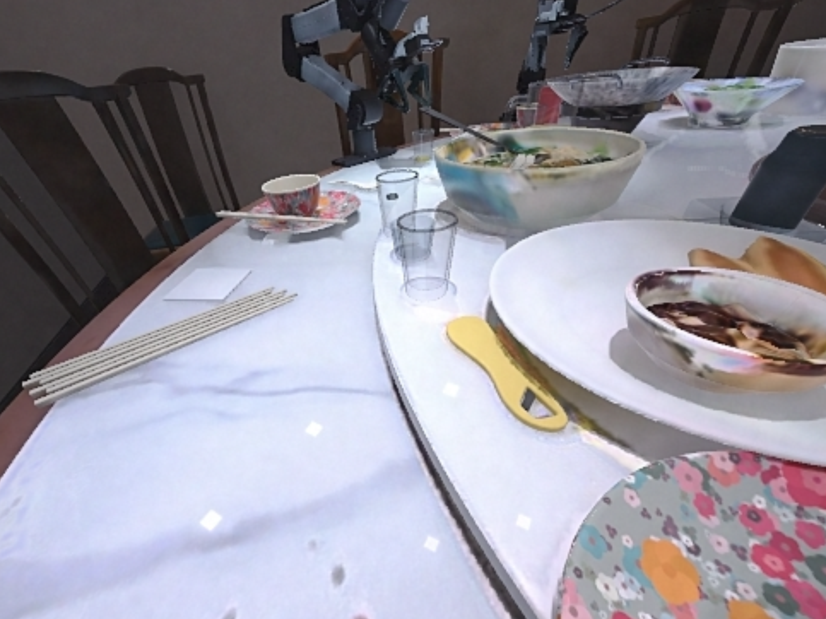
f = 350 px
Judging from the image, the clear glass at (423, 255) is about 87 mm long.
A grasp on the clear glass at (423, 255) requires a jaw opening of about 47 mm.
The noodle bowl at (597, 171) appears at a camera distance of 370 mm.
Between the small white sauce bowl at (676, 315) and the chair at (159, 117), the one that lies farther from the camera is the chair.
Measured from the camera, the farther of the clear glass at (423, 255) and the wooden chair at (48, 159) is the wooden chair.
